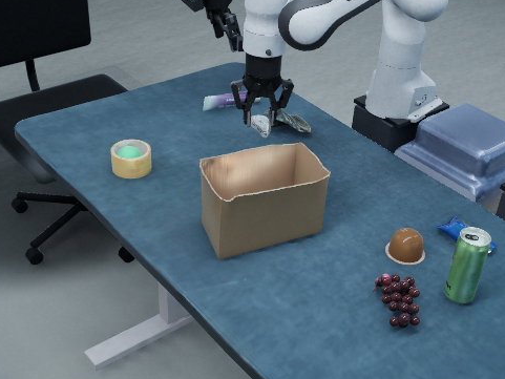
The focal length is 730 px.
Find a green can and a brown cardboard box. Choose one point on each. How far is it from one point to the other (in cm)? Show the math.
Green can: at (469, 257), depth ≈ 131.3 cm
Brown cardboard box: at (247, 204), depth ≈ 138.4 cm
Difference in the image plane ≈ 41.3 cm
Depth difference = 138.4 − 131.3 = 7.1 cm
Distance = √(difference in the image plane² + depth difference²) = √(41.3² + 7.1²) = 41.9 cm
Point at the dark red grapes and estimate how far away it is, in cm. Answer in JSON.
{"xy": [398, 293], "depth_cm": 133.5}
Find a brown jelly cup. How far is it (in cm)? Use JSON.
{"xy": [400, 245], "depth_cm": 146.0}
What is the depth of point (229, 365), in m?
2.213
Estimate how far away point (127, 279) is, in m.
2.498
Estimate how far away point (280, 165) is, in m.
1.542
